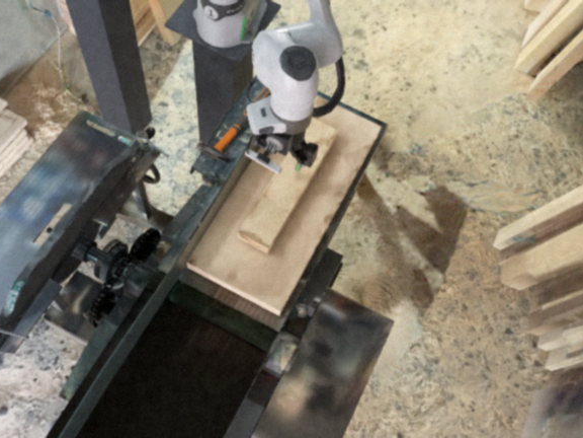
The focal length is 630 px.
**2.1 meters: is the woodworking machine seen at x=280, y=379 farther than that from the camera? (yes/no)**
no

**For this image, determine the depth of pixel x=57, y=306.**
1.51 meters

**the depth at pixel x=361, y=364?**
1.47 meters

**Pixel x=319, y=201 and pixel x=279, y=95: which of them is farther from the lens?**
pixel x=319, y=201

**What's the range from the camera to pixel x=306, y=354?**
1.47 meters

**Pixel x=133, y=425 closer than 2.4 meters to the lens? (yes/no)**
yes

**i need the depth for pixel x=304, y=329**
1.51 meters

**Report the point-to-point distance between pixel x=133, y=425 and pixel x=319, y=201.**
0.66 meters

